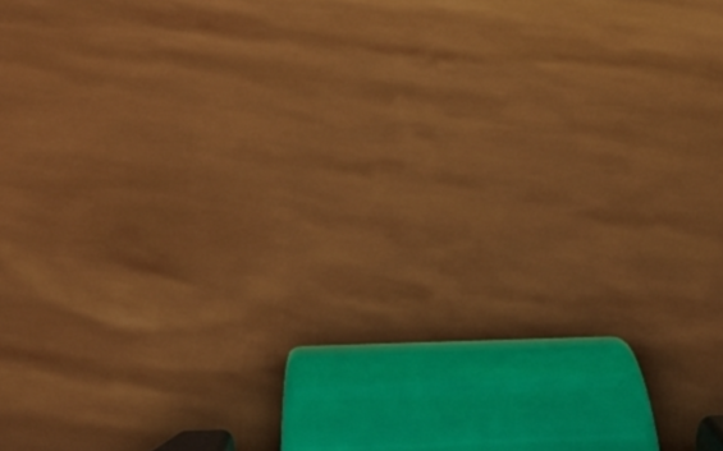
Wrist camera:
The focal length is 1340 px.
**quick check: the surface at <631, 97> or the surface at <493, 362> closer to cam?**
surface at <493, 362>

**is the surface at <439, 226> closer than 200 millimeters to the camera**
Yes.

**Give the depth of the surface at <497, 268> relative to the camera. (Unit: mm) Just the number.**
126

